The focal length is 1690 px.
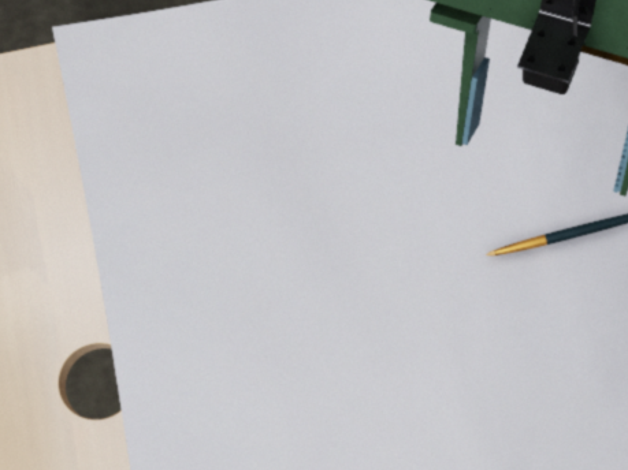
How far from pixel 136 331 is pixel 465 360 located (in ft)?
0.729

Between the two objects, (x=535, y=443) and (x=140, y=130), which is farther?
(x=140, y=130)

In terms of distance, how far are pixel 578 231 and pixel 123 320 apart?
31.2 cm

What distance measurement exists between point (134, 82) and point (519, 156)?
0.272m

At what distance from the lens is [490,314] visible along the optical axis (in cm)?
113.0

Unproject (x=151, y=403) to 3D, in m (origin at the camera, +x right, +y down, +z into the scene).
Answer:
(-0.108, 0.112, 1.135)

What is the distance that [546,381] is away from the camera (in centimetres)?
111.7

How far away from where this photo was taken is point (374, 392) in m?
1.124

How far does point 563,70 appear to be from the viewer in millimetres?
829

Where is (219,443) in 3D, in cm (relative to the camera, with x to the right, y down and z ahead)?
(-6.2, 13.8, 112.5)

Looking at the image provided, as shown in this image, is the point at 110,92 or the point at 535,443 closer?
the point at 535,443

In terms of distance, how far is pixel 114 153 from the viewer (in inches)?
46.31

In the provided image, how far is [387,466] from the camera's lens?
1.112m

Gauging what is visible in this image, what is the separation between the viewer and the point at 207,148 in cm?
117.2

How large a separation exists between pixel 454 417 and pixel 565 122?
0.219m

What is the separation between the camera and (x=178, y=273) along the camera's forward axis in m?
1.154

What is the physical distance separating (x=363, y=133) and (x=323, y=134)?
2.7cm

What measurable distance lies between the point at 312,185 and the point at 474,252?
0.120 metres

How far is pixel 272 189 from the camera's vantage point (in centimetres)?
116.2

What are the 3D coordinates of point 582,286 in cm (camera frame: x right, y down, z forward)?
(18.1, 3.5, 112.9)
